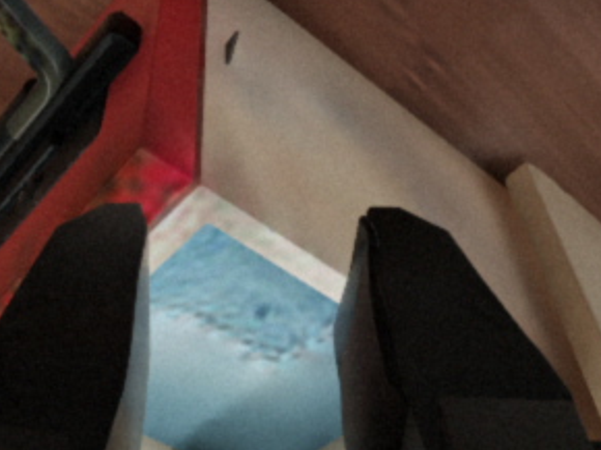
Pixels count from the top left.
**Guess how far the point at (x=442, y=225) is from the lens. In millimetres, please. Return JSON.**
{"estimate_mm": 202}

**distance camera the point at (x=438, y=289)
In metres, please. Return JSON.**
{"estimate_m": 0.103}

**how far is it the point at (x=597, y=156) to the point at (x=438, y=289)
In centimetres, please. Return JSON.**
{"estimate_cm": 16.3}

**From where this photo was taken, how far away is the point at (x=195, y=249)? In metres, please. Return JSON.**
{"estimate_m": 0.206}

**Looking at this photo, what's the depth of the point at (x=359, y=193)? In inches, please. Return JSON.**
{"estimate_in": 7.1}

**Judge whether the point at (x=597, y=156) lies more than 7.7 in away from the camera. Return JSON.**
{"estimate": true}

